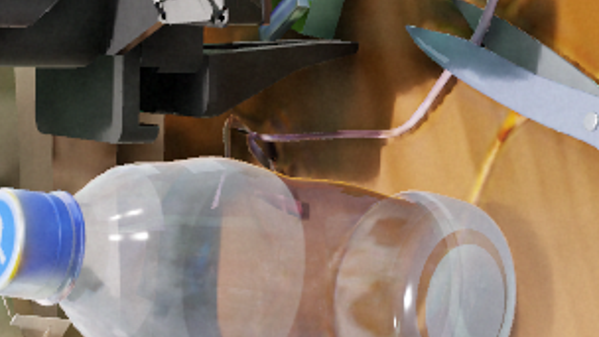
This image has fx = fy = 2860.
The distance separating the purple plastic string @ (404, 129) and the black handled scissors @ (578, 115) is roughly 0.087 m.
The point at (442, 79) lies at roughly 0.909 m from the camera.
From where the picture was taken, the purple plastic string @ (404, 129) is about 0.924 m away.
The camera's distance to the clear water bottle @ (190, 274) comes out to 0.802 m.
